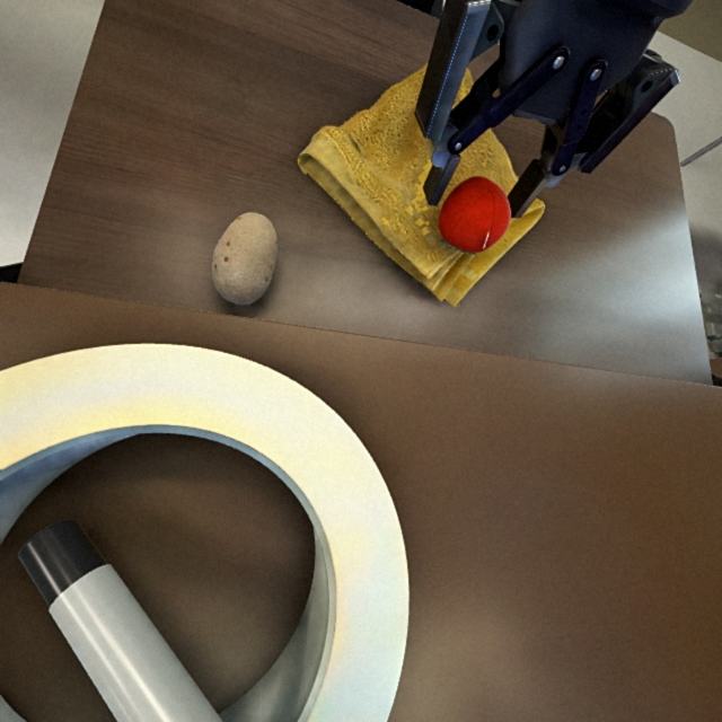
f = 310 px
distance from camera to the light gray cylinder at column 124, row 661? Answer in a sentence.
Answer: From the lens, the light gray cylinder at column 124, row 661 is about 2.2 inches away.
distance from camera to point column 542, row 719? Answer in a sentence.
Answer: From the lens, point column 542, row 719 is about 3.9 inches away.
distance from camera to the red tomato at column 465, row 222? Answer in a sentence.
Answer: From the lens, the red tomato at column 465, row 222 is about 8.8 inches away.
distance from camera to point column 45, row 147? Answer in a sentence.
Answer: From the lens, point column 45, row 147 is about 33.6 inches away.
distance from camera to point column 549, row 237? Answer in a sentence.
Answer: From the lens, point column 549, row 237 is about 12.4 inches away.
